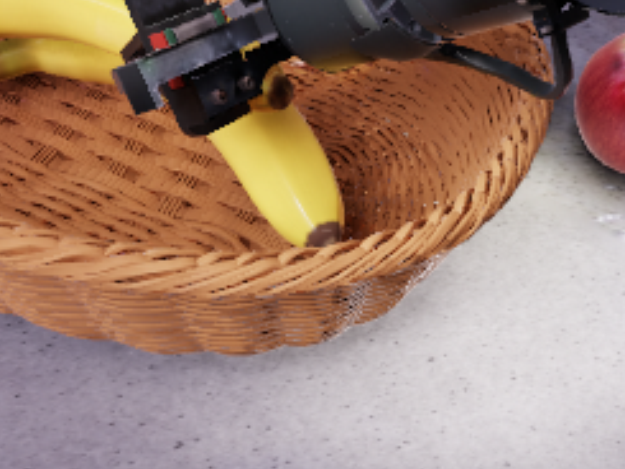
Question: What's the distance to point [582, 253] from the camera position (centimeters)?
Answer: Point [582, 253] lies at roughly 47 centimetres from the camera.

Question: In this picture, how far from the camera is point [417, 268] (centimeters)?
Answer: Looking through the camera, point [417, 268] is about 37 centimetres away.

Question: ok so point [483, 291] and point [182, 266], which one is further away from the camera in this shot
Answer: Looking at point [483, 291] and point [182, 266], the one further back is point [483, 291].

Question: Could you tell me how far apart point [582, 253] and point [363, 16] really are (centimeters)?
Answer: Point [363, 16] lies at a distance from point [582, 253] of about 18 centimetres.

